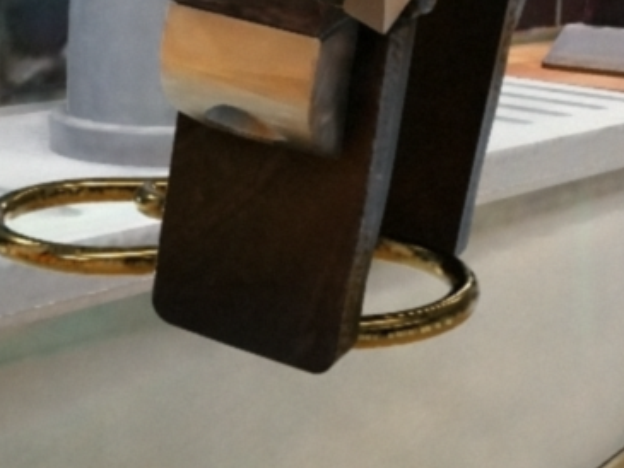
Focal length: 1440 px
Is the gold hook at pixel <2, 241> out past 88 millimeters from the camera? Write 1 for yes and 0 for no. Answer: 1
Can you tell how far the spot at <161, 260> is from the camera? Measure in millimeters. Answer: 153 millimeters, roughly.
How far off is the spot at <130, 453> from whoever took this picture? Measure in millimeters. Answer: 264 millimeters or so.
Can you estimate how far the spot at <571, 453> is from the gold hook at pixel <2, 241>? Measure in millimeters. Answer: I get 241 millimeters.
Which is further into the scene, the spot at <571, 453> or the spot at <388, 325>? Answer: The spot at <571, 453> is more distant.
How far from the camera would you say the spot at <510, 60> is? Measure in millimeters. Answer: That's 488 millimeters.
